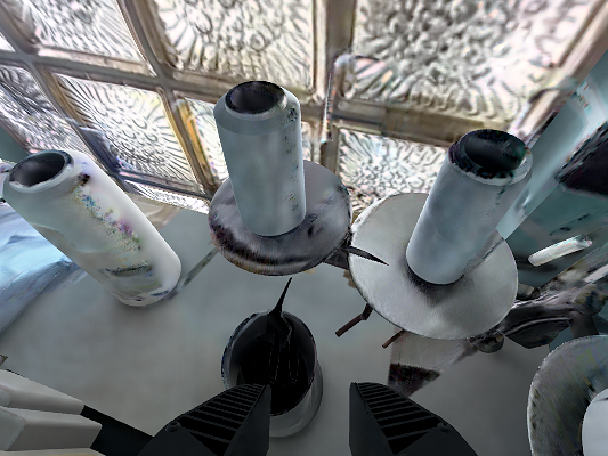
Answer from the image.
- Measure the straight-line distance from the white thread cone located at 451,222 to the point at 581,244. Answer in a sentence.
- The straight-line distance between the white thread cone located at 451,222 and the point at 581,244 is 111 millimeters.
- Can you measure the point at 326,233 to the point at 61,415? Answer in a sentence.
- A straight line from the point at 326,233 to the point at 61,415 would be 261 millimeters long.
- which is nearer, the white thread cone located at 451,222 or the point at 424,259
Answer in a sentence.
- In the depth comparison of the white thread cone located at 451,222 and the point at 424,259, the closer one is the white thread cone located at 451,222.
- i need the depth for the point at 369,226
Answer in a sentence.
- The point at 369,226 appears at a camera distance of 243 millimeters.
